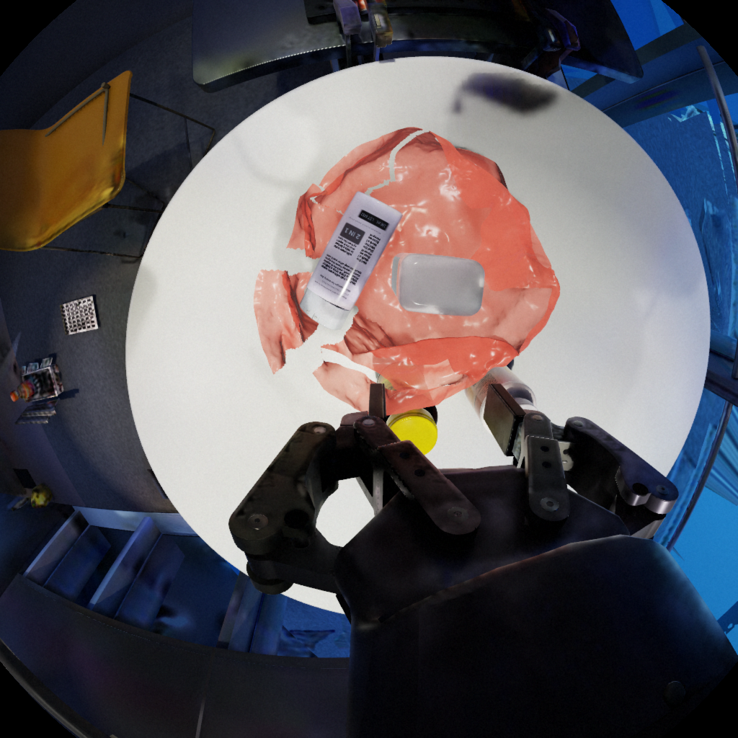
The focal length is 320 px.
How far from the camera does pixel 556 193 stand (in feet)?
0.860

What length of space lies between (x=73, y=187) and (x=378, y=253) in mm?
918

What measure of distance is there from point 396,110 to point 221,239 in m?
0.213

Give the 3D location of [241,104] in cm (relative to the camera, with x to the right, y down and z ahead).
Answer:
(-56.4, -117.5, 102.3)

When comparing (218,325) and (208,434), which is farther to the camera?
(208,434)

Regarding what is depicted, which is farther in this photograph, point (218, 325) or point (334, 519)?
point (334, 519)

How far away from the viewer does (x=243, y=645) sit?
1024 mm

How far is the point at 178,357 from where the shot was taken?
12.94 inches

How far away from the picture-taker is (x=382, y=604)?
0.175ft

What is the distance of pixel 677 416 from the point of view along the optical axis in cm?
36.0

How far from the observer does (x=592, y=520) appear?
68mm

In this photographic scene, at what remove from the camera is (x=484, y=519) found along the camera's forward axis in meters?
0.075

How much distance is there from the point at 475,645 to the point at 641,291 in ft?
1.440

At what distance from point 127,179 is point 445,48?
5.385 ft

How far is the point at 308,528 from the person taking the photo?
72 millimetres

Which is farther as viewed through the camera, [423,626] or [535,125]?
[535,125]

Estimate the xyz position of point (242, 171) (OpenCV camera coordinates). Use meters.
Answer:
(-0.123, -0.193, 0.259)
